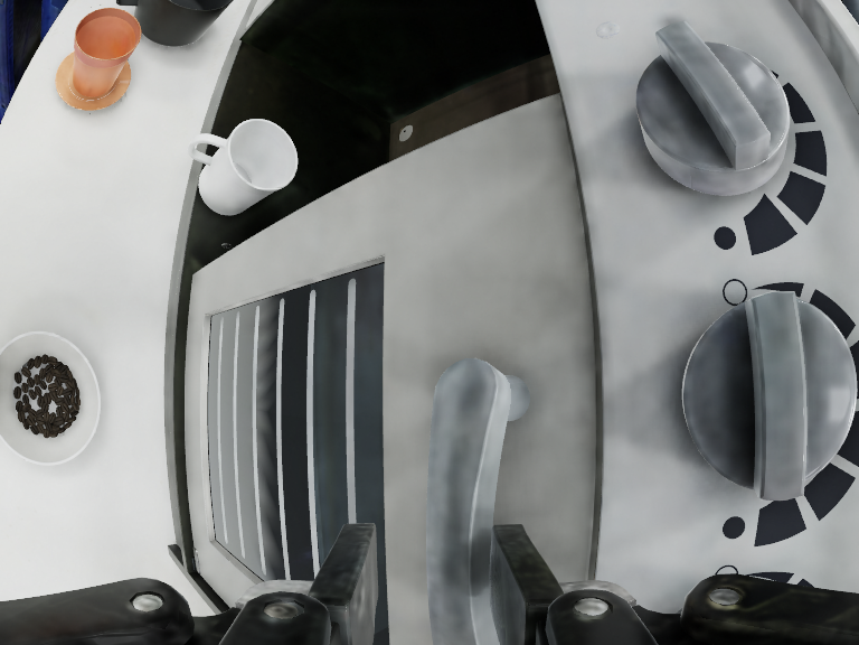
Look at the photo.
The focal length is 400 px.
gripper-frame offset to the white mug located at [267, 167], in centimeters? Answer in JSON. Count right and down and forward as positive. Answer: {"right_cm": -16.3, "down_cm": -24.5, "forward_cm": 24.1}
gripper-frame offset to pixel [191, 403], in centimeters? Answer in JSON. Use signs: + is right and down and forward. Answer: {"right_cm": -20.0, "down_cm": -1.5, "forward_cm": 20.5}
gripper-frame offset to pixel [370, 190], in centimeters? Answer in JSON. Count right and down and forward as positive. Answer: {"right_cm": -2.6, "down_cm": -12.4, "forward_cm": 6.9}
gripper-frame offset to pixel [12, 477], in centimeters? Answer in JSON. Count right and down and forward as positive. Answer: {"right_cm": -39.3, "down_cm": 7.3, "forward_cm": 13.0}
